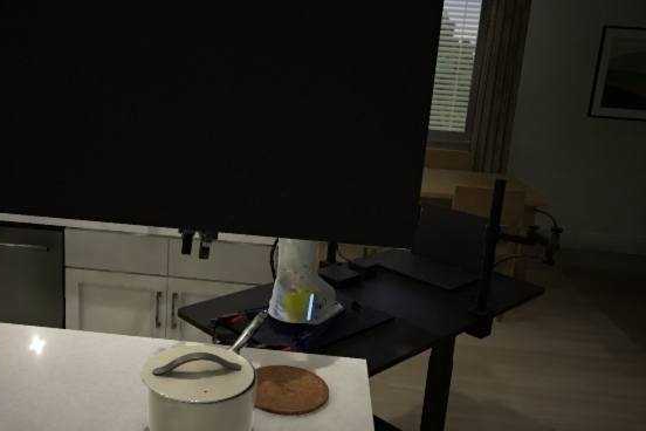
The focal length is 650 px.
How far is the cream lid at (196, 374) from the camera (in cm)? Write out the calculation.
True span ≈ 20.2 cm
Opposite edges: (140, 374), (253, 374)
Span in pixels = 253 - 140 = 113 px
Depth = focal length × true span / span in pixels = 650 × 20.2 / 113 = 116.2 cm
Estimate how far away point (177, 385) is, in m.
1.118
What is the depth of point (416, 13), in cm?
67.2
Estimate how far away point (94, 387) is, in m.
1.311
